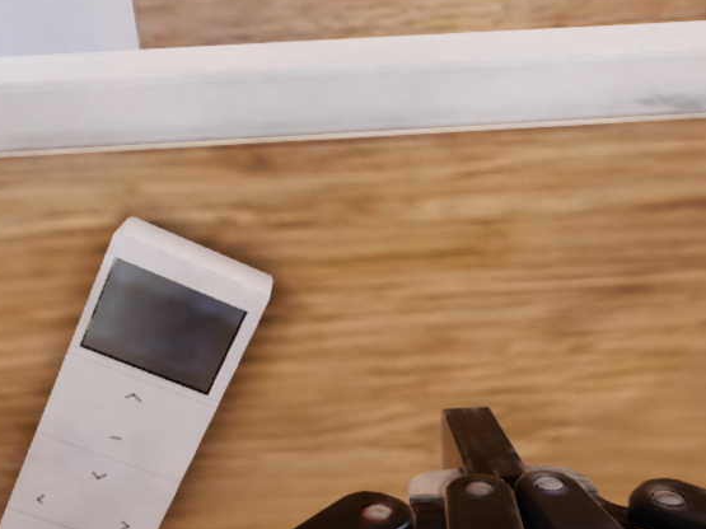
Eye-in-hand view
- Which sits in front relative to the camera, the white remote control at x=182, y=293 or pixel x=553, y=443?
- Closer: the white remote control at x=182, y=293
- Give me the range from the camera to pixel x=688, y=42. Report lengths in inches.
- Roughly 7.6 inches from the viewpoint.
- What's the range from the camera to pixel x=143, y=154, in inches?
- 6.9 inches from the camera.
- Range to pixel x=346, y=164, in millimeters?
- Around 178 millimeters.
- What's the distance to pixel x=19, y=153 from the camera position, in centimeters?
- It's 17.9 centimeters away.
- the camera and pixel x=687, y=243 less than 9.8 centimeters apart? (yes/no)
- no
